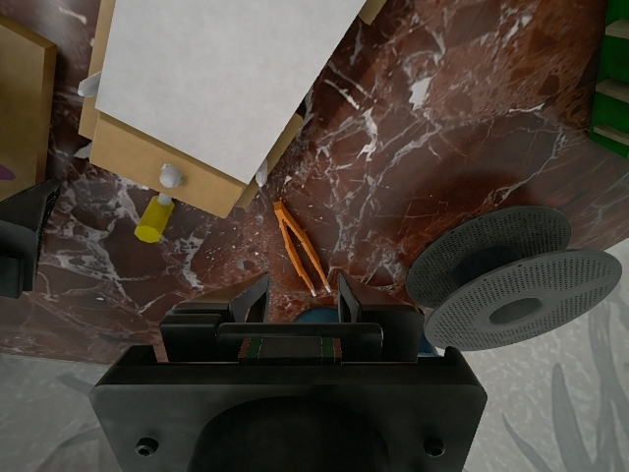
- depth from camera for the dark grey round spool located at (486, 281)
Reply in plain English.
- It's about 254 millimeters away.
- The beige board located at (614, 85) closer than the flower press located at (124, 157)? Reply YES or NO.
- NO.
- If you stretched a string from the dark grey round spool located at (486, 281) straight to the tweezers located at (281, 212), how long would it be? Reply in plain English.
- It comes to 200 millimeters.
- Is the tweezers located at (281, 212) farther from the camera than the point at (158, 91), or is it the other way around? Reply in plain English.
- The tweezers located at (281, 212) is more distant.
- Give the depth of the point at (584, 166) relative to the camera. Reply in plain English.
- Close to 258 millimeters.
